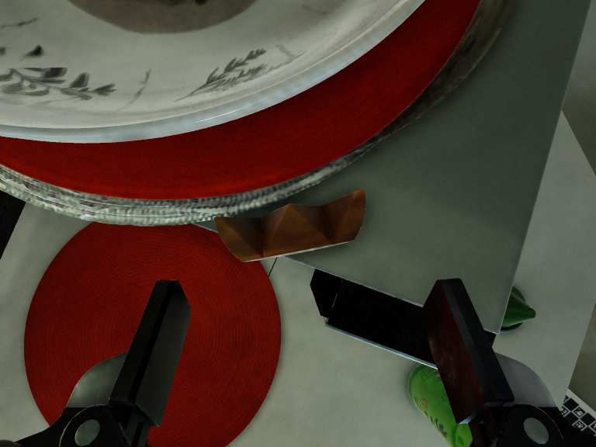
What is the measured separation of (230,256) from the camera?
1.570 ft

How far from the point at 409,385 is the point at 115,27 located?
0.489 meters

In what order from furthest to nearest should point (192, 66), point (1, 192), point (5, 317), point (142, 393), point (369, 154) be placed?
point (5, 317) > point (1, 192) > point (369, 154) > point (192, 66) > point (142, 393)

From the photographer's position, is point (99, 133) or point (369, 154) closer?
point (99, 133)

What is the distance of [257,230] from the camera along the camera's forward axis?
6.62 inches

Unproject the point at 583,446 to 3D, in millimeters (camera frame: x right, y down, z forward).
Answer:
(66, 52, 75)

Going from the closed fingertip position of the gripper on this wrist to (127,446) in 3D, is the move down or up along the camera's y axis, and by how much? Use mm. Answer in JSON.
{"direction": "down", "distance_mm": 33}

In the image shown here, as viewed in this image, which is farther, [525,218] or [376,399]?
[376,399]

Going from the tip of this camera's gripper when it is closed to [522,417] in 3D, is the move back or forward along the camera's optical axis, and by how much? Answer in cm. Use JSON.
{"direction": "back", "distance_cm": 4.9}

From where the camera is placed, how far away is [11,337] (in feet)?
1.548

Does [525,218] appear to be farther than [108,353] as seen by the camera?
No

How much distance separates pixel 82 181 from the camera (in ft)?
0.554

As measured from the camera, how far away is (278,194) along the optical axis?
0.579 ft

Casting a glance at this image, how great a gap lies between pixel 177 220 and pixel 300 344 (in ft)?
1.134

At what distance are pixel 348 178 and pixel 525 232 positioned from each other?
0.102m

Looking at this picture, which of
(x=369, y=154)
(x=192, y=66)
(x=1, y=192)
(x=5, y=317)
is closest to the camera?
(x=192, y=66)

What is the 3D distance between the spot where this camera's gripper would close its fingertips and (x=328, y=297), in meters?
0.066

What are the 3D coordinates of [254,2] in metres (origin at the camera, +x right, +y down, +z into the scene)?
(-0.023, -0.118, 0.172)

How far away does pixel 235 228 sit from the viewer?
0.514ft

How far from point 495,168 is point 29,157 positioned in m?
0.254

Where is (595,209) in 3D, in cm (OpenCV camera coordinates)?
(44.5, -2.1, 48.3)

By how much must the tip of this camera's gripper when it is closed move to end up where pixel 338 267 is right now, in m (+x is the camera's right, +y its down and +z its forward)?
(0.019, 0.008, 0.054)

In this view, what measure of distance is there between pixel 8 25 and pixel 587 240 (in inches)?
26.28

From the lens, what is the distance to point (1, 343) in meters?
0.471

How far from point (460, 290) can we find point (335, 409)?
0.426 metres

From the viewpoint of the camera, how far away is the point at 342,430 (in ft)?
1.477

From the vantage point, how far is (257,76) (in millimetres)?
139
